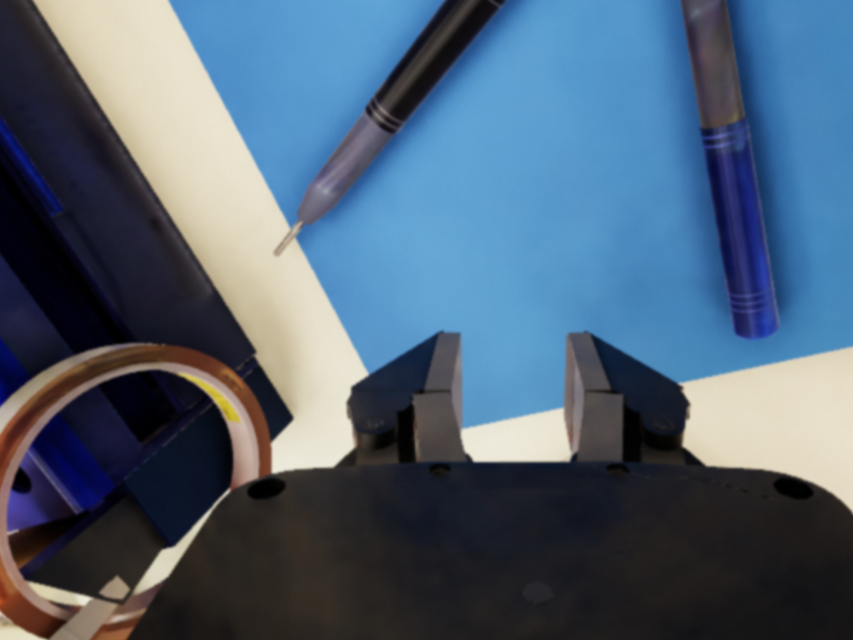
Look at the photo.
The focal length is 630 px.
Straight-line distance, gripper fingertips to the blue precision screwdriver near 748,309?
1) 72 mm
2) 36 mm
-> 1
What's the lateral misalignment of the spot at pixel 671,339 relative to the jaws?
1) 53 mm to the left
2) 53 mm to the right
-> 2
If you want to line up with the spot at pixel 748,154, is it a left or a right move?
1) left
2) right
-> 2
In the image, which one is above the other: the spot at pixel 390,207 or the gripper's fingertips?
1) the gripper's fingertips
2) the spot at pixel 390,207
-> 2
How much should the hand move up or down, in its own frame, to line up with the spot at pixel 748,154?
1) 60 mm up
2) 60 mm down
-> 1
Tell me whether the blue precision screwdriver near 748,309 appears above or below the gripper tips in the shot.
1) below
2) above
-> 2
